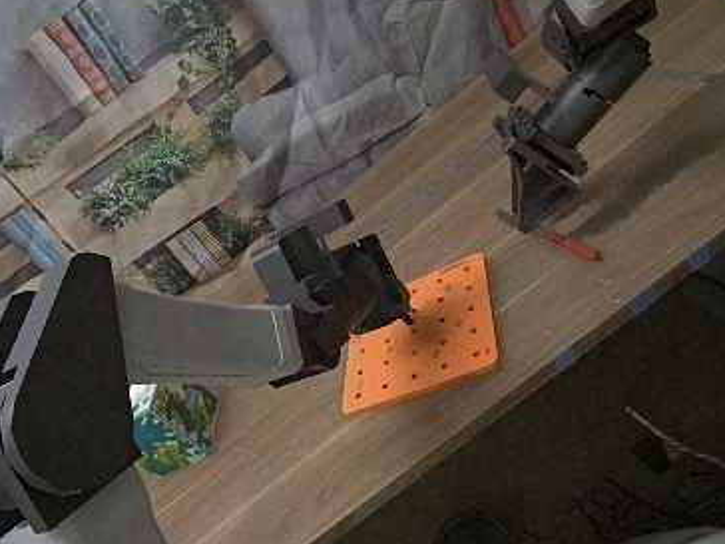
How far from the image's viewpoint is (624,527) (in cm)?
123.2

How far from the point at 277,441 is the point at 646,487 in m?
0.974

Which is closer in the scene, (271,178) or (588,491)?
(271,178)

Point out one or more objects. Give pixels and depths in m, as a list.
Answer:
- orange pegboard (461, 307): 0.718 m

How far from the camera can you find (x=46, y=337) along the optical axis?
25.0 cm

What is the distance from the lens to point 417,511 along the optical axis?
1.558m

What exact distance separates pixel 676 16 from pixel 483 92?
0.331 meters

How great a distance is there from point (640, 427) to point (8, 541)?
4.784 feet

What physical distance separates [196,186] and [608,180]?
72.9 centimetres

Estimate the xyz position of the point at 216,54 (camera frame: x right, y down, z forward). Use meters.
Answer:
(-0.269, -0.384, 1.036)

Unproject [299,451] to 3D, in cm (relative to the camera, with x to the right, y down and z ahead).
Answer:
(-8.4, 23.4, 70.1)

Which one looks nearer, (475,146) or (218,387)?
(218,387)

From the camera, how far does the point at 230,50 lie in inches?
41.47

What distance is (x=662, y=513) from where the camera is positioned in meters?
1.229

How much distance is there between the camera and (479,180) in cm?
94.1

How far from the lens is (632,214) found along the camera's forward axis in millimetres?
691

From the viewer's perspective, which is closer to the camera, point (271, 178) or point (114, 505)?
point (114, 505)

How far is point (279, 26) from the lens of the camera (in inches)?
43.51
